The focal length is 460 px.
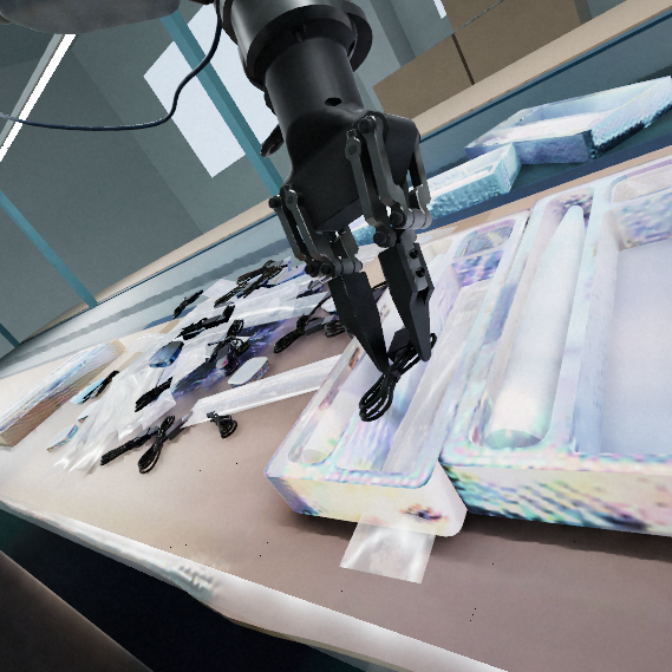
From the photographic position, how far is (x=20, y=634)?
0.160 m

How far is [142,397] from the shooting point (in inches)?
18.91

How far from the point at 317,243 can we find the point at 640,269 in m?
0.192

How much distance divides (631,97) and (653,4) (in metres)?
0.668

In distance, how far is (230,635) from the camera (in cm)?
123.1

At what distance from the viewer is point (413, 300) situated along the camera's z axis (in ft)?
0.750

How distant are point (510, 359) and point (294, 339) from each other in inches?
11.02

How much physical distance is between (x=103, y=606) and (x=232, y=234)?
4.637 ft

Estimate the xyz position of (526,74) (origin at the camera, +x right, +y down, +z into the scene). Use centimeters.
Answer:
(44.3, -61.0, 106.2)

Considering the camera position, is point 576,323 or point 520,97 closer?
point 576,323

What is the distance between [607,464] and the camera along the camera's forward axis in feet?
0.513

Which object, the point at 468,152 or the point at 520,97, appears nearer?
the point at 468,152

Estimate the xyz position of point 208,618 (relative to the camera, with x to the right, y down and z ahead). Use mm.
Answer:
(-366, 805, 1322)

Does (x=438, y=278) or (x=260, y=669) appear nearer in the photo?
(x=438, y=278)

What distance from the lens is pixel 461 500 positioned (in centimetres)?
20.6

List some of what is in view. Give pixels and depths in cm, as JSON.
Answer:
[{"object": "tray", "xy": [572, 130], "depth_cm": 49.5}, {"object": "black cord", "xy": [406, 350], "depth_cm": 24.3}, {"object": "long translucent plastic sachet", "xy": [261, 387], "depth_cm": 40.7}]

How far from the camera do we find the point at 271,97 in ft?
0.836

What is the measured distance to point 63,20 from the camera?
33.9 cm
